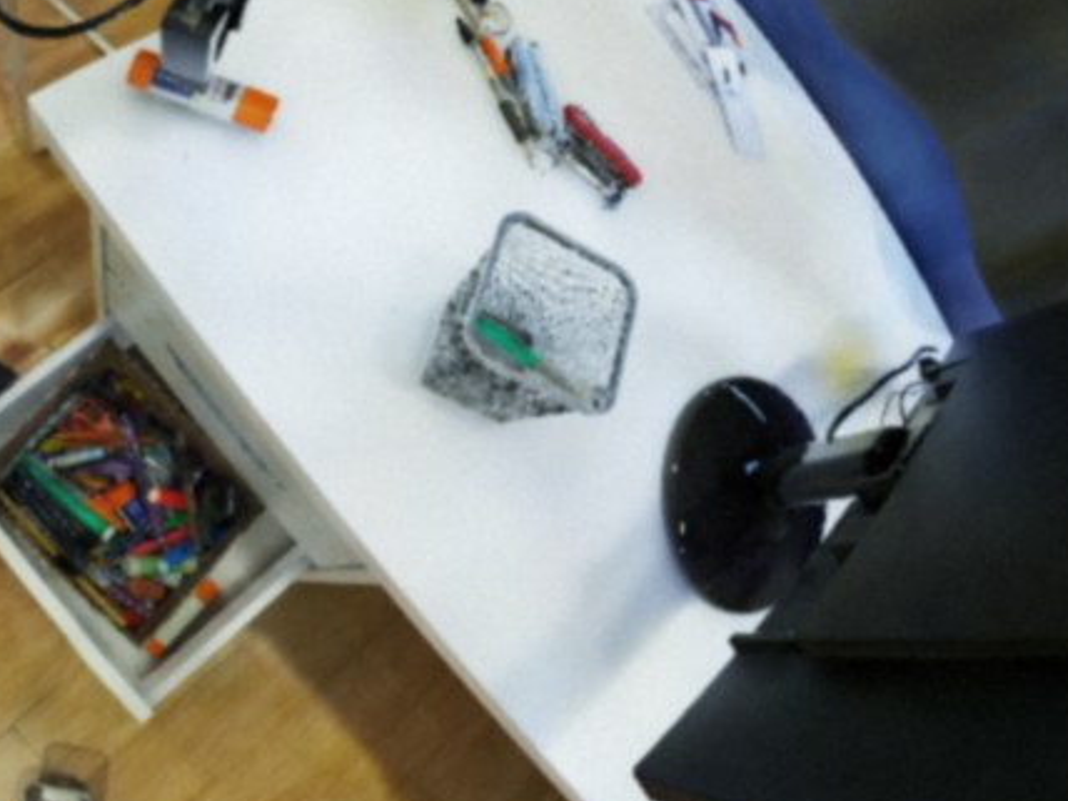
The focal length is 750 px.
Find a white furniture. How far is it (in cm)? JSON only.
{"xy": [118, 298], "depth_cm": 60.8}
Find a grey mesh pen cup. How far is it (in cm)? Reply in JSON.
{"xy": [485, 363], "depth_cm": 38.5}
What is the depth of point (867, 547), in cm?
37.9
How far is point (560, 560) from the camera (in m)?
0.511
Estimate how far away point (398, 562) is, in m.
0.465
